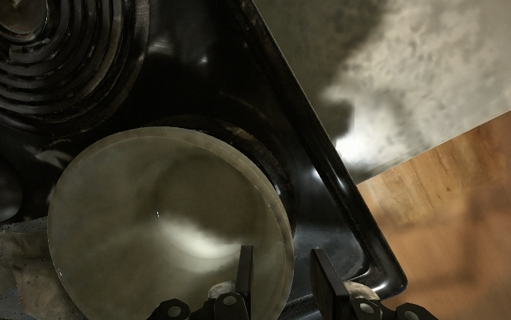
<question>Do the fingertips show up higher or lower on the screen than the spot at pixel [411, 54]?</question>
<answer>Lower.</answer>
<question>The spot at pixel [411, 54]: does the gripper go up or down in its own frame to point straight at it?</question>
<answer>Up.</answer>
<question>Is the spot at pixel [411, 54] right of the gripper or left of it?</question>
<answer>Right.</answer>
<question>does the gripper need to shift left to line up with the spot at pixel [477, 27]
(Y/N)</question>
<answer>N.</answer>
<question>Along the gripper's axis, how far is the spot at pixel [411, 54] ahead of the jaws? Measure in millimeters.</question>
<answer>Approximately 122 mm.</answer>
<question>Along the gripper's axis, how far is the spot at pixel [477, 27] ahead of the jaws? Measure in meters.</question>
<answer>Approximately 0.115 m.</answer>
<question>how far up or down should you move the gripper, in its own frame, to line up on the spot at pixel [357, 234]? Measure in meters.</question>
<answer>Down: 0.029 m.</answer>
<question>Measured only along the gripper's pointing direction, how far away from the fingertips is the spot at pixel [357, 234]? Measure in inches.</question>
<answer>Approximately 3.3 in.</answer>
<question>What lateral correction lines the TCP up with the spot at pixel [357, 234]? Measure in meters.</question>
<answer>Right: 0.076 m.</answer>
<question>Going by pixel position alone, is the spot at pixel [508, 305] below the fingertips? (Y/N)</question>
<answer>Y.</answer>
